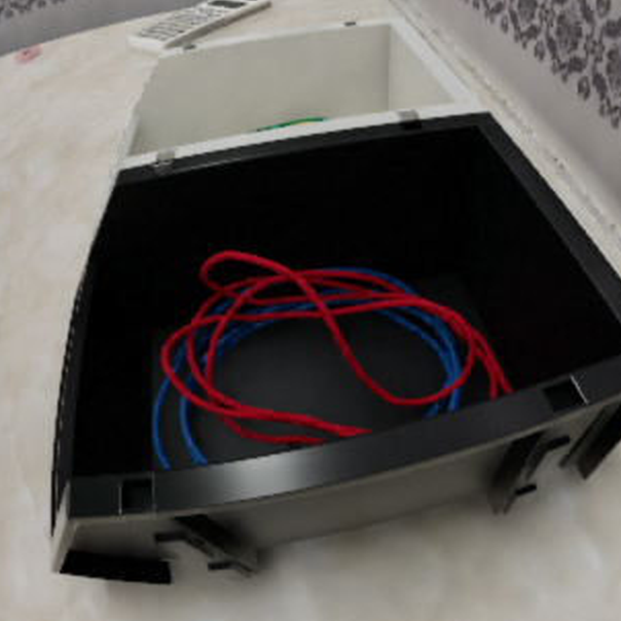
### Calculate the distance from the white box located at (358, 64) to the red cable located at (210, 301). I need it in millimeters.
roughly 159 mm

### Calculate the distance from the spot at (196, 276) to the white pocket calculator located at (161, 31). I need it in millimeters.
roughly 389 mm

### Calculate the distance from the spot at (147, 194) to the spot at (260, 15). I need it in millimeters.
roughly 432 mm

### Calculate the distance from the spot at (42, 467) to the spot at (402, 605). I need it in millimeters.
roughly 148 mm

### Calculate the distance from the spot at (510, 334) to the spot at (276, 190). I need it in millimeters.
roughly 100 mm

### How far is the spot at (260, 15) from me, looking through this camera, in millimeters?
roughly 491 mm

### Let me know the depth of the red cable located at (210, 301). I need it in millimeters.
roughly 200 mm

